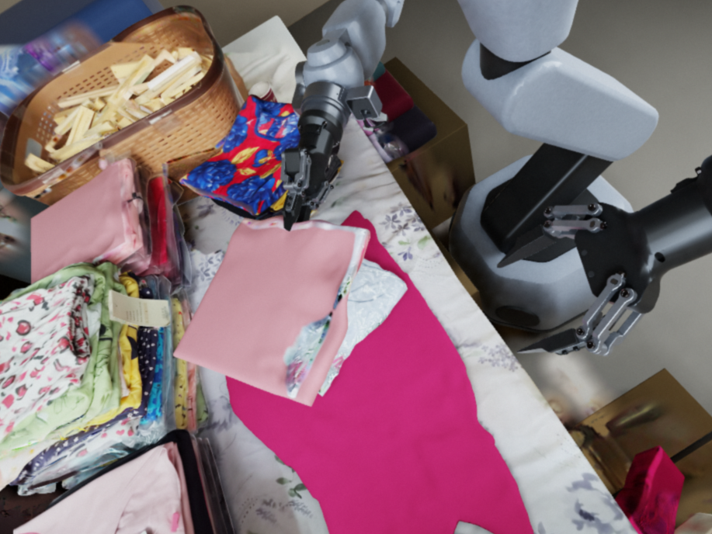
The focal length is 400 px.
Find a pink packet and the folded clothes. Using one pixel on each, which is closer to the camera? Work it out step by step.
Pink packet: at (269, 332), depth ≈ 48.4 cm
Folded clothes: at (64, 408), depth ≈ 55.3 cm
Comparison: 48.4 < 55.3
Answer: pink packet
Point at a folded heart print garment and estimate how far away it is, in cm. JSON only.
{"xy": [16, 359], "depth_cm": 59.4}
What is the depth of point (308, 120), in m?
0.585
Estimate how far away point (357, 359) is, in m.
0.701
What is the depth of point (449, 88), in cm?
193.8
